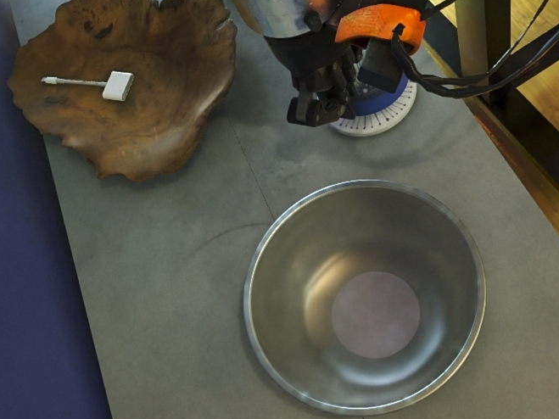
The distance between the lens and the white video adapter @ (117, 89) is 0.760 m.
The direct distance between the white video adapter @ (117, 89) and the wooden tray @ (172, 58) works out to 0.076 m.
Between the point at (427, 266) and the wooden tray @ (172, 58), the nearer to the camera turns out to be the point at (427, 266).
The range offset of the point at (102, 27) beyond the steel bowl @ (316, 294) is 0.205 m.
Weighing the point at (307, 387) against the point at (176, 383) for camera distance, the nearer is the point at (307, 387).
